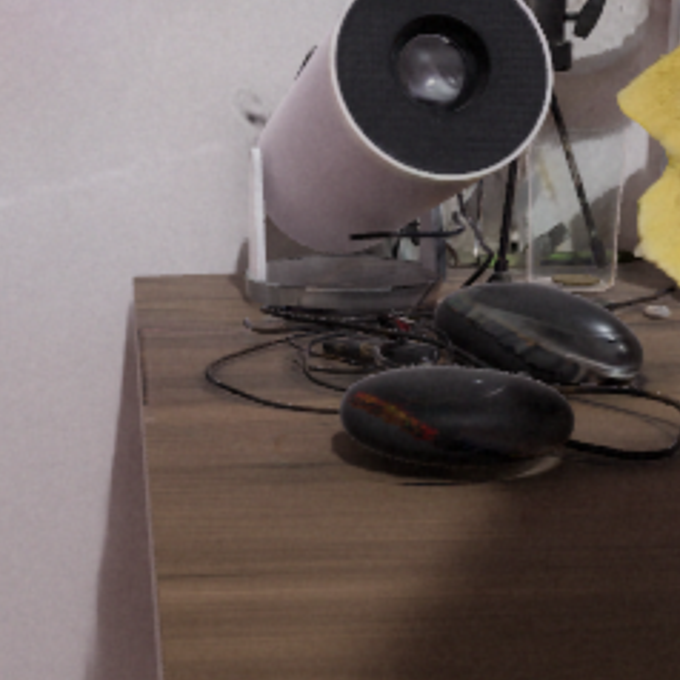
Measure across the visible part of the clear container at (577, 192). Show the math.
Physical span: about 9.2 cm
Edge pixels: (577, 126), (577, 291)
Span in pixels = 291 - 126 = 165 px
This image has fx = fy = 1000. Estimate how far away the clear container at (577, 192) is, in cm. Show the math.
Distance = focal length * physical span / span in pixels = 1000 * 9.2 / 165 = 55.8 cm
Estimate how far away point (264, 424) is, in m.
0.355
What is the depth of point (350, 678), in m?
0.201
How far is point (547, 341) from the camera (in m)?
0.381
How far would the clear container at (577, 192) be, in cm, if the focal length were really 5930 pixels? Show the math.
Distance = focal length * physical span / span in pixels = 5930 * 9.2 / 165 = 330.6 cm
